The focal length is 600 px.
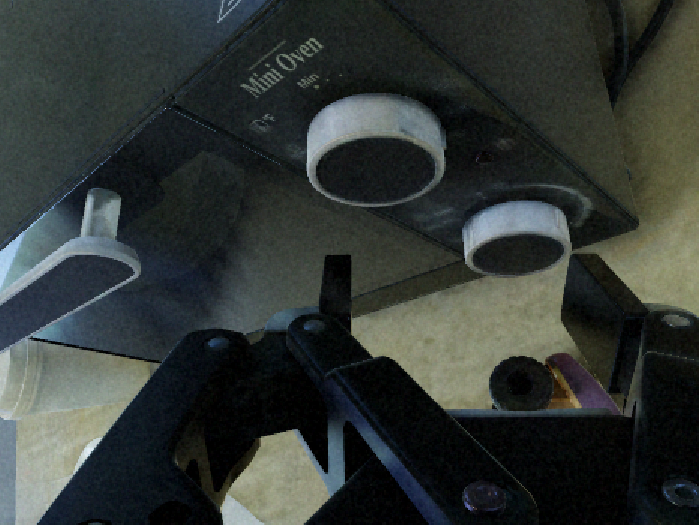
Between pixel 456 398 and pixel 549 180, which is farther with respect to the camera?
pixel 456 398

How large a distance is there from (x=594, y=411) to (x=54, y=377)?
0.505 meters

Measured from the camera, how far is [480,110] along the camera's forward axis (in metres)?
0.187

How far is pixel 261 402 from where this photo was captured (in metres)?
0.118

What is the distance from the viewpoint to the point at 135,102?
0.652 feet

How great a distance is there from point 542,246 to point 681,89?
0.116 meters

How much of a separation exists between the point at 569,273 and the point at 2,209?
0.818 feet

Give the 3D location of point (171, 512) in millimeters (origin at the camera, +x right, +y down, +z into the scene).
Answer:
(-24, 33, 79)

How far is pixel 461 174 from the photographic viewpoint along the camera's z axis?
0.219 meters

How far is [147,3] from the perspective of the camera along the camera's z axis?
203 mm

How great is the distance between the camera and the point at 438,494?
2.90 inches

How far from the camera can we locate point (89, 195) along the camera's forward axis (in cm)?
22.4

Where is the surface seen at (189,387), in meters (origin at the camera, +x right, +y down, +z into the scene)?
(-0.027, 0.021, 0.102)

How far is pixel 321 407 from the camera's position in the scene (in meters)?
0.123

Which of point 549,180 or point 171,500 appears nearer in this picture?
point 171,500

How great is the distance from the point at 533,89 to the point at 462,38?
4.3 centimetres

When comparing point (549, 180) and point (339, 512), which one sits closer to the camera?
point (339, 512)
